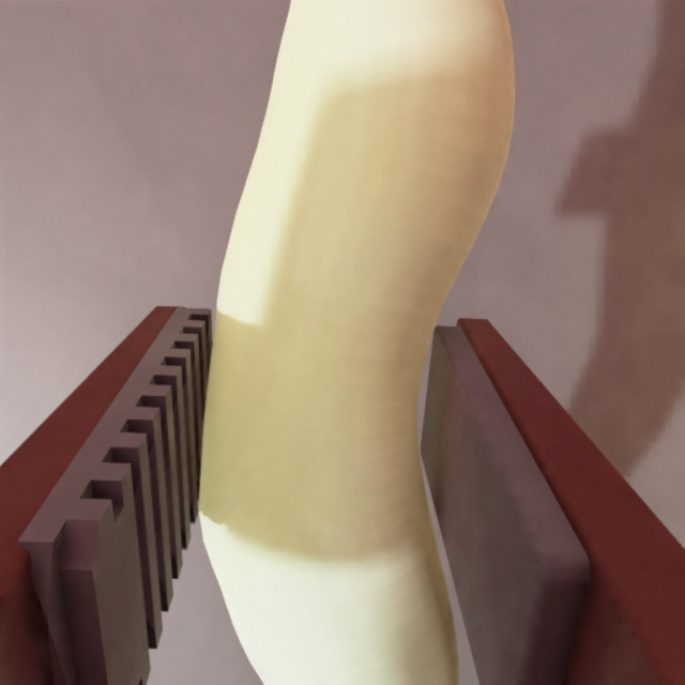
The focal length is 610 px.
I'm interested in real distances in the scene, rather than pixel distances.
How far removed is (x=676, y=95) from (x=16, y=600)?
192 mm

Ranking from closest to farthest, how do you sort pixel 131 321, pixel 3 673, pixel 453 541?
pixel 3 673 < pixel 453 541 < pixel 131 321

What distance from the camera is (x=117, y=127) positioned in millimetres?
155

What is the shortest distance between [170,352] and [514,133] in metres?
0.13

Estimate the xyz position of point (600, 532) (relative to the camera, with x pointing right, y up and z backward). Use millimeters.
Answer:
(16, -12, -38)

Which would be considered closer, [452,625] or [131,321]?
[452,625]

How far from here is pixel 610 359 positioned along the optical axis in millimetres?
166

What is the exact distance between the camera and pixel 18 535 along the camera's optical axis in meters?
0.04

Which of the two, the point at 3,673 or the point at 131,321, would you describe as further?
the point at 131,321

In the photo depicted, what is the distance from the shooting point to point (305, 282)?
0.192ft

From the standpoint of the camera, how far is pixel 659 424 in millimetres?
167

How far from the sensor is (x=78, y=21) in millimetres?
154

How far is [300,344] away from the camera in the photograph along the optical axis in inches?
2.32

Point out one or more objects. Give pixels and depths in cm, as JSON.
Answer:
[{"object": "curved cream strip", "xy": [409, 199], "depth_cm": 5.7}]

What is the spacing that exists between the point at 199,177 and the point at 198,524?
8.9 centimetres

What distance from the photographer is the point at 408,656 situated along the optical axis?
2.74 inches

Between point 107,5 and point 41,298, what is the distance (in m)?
0.08

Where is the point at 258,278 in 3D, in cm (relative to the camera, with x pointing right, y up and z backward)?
(-0.8, 0.6, -6.1)
